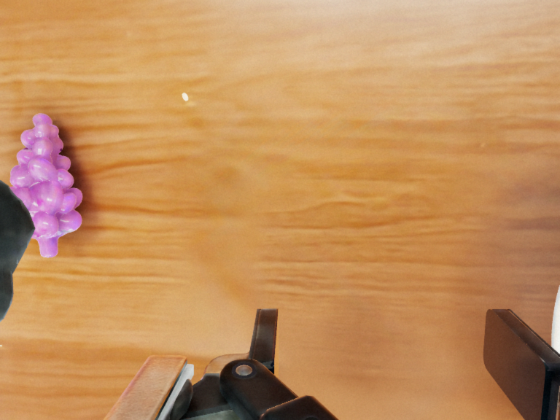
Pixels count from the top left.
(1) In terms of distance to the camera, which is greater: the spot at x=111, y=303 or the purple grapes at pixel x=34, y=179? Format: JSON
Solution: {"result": "spot at x=111, y=303"}
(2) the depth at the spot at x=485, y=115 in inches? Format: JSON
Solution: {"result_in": 9.5}
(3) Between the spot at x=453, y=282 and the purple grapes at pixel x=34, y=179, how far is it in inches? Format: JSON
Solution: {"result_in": 9.7}
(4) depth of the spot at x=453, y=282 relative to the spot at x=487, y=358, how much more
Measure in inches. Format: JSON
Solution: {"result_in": 4.2}
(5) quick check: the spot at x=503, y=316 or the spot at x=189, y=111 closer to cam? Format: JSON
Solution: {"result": "spot at x=503, y=316"}
